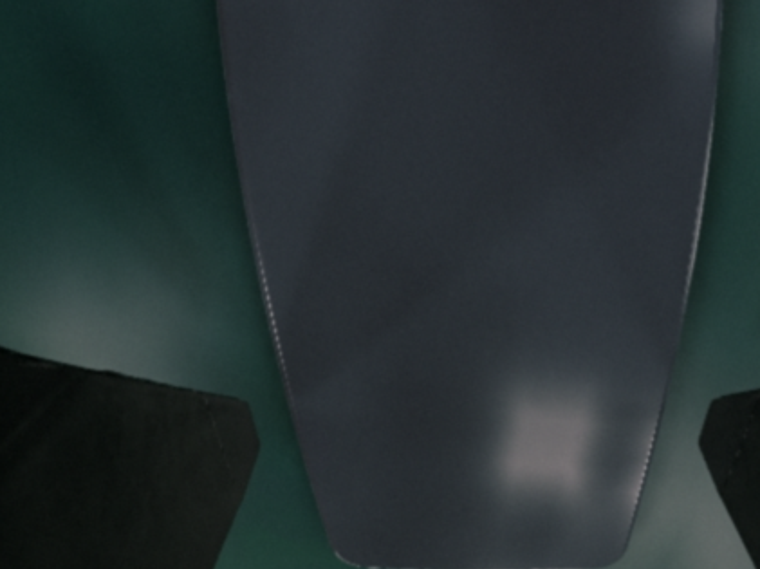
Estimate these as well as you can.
Q: How big is the sideways gap from the hand to pixel (37,235), and which way? Measure in inches. Return JSON. Count left as positive.
A: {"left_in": 3.8}
Q: From the wrist camera's point of view, how high or low is pixel (37,235) relative to the gripper's aim? Measure in inches. Return JSON. Count up as positive.
A: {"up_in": 1.0}
Q: Checking: how far is pixel (37,235) from my camera right now? Measure in inches. Return JSON.
A: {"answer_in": 3.9}
